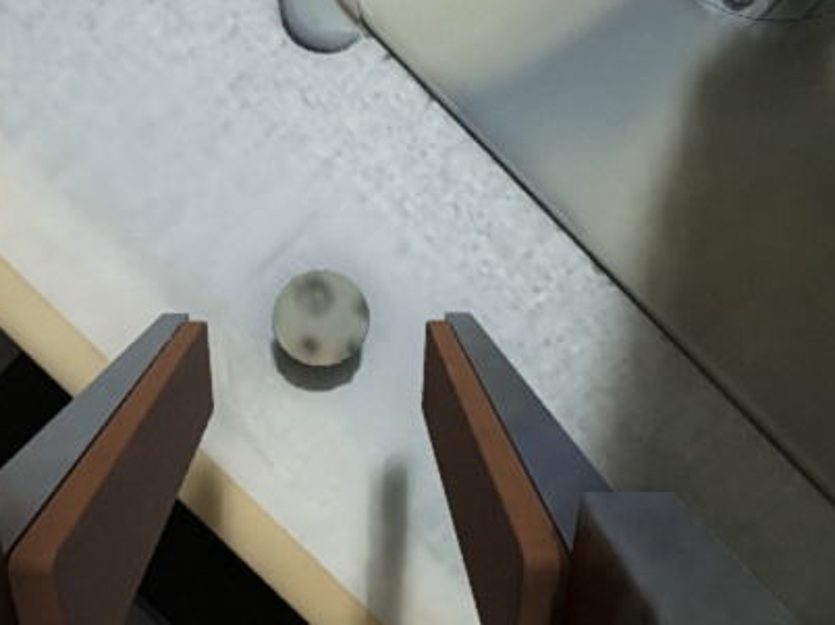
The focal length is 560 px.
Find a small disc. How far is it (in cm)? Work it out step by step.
Pixel: (325, 314)
Edges: (320, 267), (320, 367)
Span in pixels = 367 - 267 = 100 px
Physical span ≈ 2.0 cm
Distance = focal length × physical span / span in pixels = 560 × 2.0 / 100 = 11.2 cm
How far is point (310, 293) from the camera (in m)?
0.113
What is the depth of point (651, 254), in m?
0.121
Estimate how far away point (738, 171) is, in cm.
12.0
